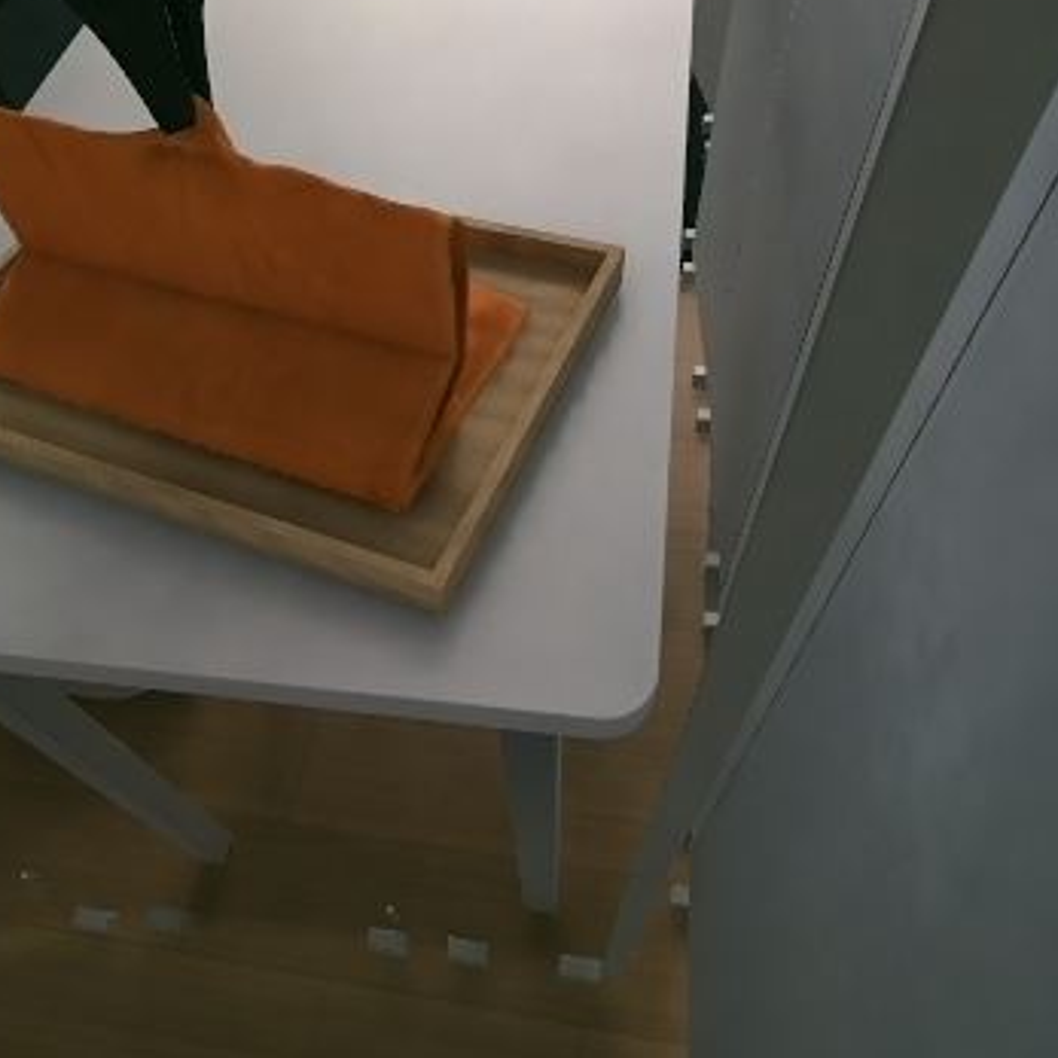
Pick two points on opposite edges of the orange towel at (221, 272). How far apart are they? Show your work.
Actual span ≈ 16.0 cm
Edges: (166, 435), (260, 161)
Span in the image = sqrt((260 - 166)^2 + (435 - 161)^2) = 290 px
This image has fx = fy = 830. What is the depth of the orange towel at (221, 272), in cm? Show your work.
Depth = focal length * actual span / span in the image = 830 * 16.0 / 290 = 45.8 cm
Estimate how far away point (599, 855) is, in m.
1.10
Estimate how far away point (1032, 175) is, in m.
0.31
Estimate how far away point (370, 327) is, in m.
0.45
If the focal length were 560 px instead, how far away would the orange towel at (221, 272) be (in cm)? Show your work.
Depth = focal length * actual span / span in the image = 560 * 16.0 / 290 = 30.9 cm
